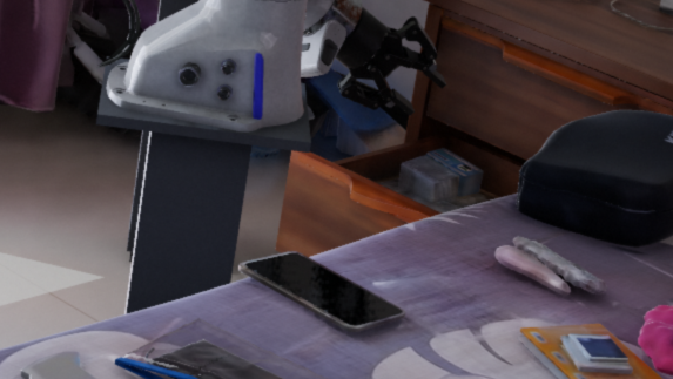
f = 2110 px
pixel x=186, y=209 camera range: 2.39 meters.
closest between pixel x=397, y=374 and pixel x=108, y=200: Pixel x=397, y=374.
measured depth of the clear zippered pouch at x=192, y=337: 1.82 meters.
camera proximity the phone at x=334, y=295 vs the translucent wrapped box at x=426, y=176: The phone.
the phone at x=334, y=295 / the black zip case at x=611, y=183 distance: 0.39 meters.
range delta pixel x=426, y=185 minus pixel x=251, y=34: 0.72 meters.
closer to viewer the black zip case at x=611, y=183 vs pixel x=452, y=357: Pixel x=452, y=357.
